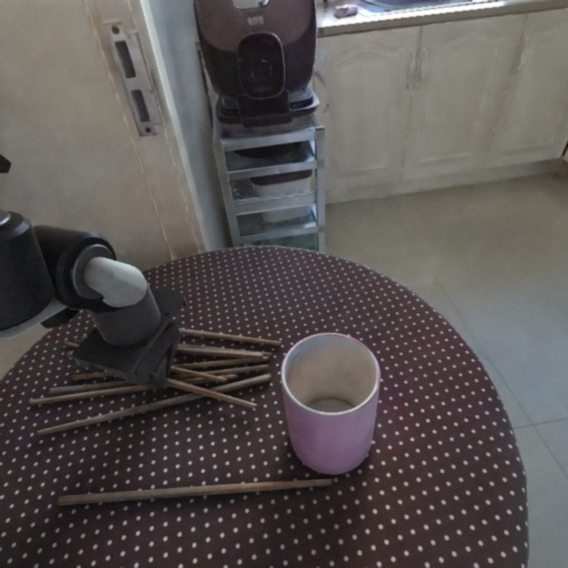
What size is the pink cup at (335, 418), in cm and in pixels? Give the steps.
Real span: about 13.1 cm
Opposite edges: (324, 332), (343, 472)
Apparent span = sqrt((343 - 324)^2 + (472 - 332)^2) = 141 px
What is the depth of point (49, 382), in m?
0.475
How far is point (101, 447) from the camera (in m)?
0.407
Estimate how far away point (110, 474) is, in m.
0.386
